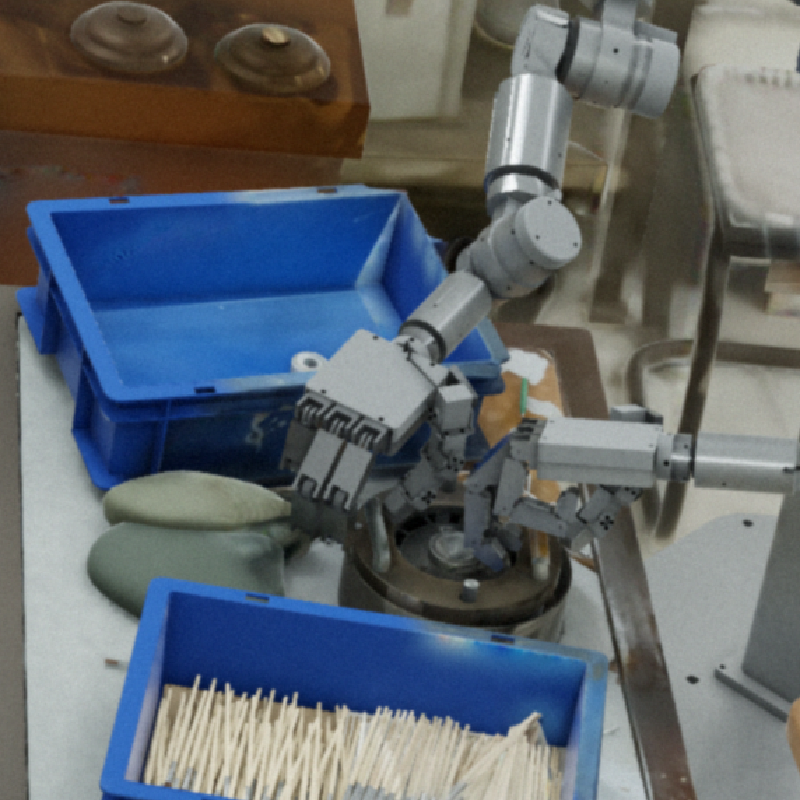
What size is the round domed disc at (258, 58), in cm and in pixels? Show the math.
Physical size ≈ 12.9 cm
Edge pixels: (213, 58), (328, 58)
Apparent size = 328 − 213 = 115 px
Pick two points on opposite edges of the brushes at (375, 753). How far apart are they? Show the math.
Physical size ≈ 35.3 cm
Edge pixels: (156, 716), (563, 785)
Apparent size = √((563 − 156)² + (785 − 716)²) = 413 px
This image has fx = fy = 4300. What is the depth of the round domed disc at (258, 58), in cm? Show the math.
Depth = focal length × physical size ÷ apparent size = 4300 × 12.9 ÷ 115 = 482.3 cm
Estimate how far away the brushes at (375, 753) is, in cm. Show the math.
Depth = focal length × physical size ÷ apparent size = 4300 × 35.3 ÷ 413 = 367.5 cm
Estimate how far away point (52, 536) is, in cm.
391.2
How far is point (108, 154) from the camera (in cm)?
476.2
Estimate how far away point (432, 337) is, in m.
3.877
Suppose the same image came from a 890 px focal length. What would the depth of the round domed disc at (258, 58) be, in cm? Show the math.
Depth = focal length × physical size ÷ apparent size = 890 × 12.9 ÷ 115 = 99.8 cm
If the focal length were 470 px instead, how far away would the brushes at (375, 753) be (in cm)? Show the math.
Depth = focal length × physical size ÷ apparent size = 470 × 35.3 ÷ 413 = 40.2 cm
